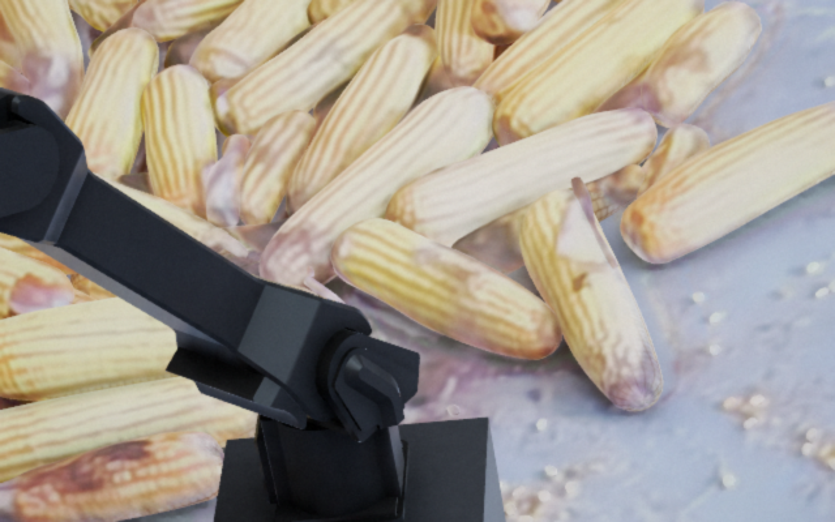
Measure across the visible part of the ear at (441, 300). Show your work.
True size ≈ 5.1 cm
Endpoints: (428, 328), (466, 254)
Size in pixels = sqrt((466 - 428)^2 + (328 - 254)^2) = 83 px
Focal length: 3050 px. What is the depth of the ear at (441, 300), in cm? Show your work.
Depth = focal length * true size / size in pixels = 3050 * 5.1 / 83 = 187.4 cm
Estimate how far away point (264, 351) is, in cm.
141.5
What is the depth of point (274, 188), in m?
2.01
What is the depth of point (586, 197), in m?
1.92
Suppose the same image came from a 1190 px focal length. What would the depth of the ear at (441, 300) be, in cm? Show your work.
Depth = focal length * true size / size in pixels = 1190 * 5.1 / 83 = 73.1 cm
